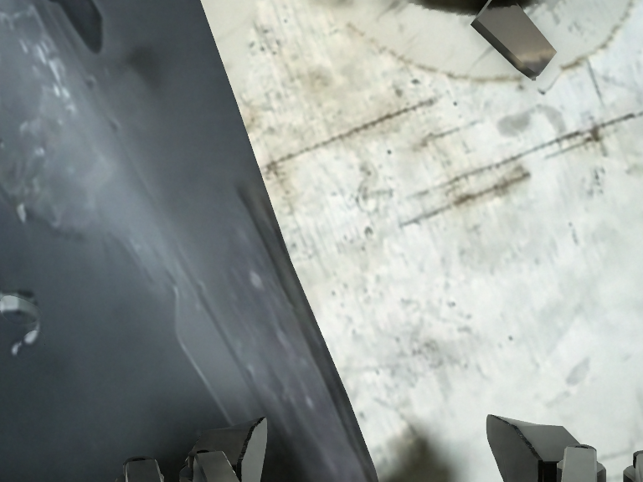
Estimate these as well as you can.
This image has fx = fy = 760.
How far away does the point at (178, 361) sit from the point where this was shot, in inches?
10.2 in or so.

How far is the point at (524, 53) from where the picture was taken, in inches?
It's roughly 14.0 in from the lens.

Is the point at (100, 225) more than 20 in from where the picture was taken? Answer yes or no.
no

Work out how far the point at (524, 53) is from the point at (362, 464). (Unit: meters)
~0.200 m

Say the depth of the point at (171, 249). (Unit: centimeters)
Approximately 25.7 cm.

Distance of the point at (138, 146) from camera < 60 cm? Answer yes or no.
yes

